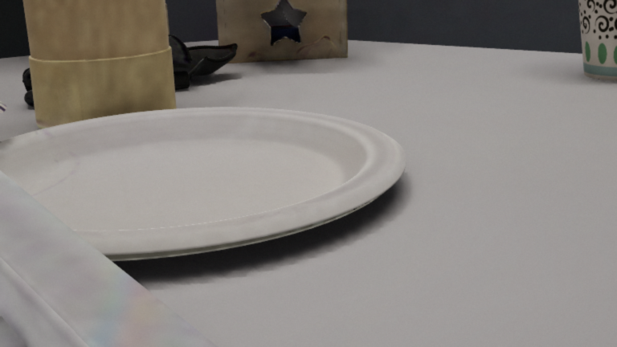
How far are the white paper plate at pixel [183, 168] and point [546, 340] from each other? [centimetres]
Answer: The real-world distance between the white paper plate at pixel [183, 168] and point [546, 340] is approximately 22.4 cm.
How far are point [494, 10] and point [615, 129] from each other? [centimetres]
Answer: The real-world distance between point [494, 10] and point [615, 129] is approximately 160.7 cm.
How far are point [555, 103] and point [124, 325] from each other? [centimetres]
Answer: The real-world distance between point [555, 103] and point [124, 325] is approximately 43.8 cm.
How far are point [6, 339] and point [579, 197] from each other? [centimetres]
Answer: The real-world distance between point [6, 339] and point [579, 197] is approximately 24.4 cm.
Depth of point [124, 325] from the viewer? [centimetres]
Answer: Point [124, 325] appears at a camera distance of 13.6 cm.
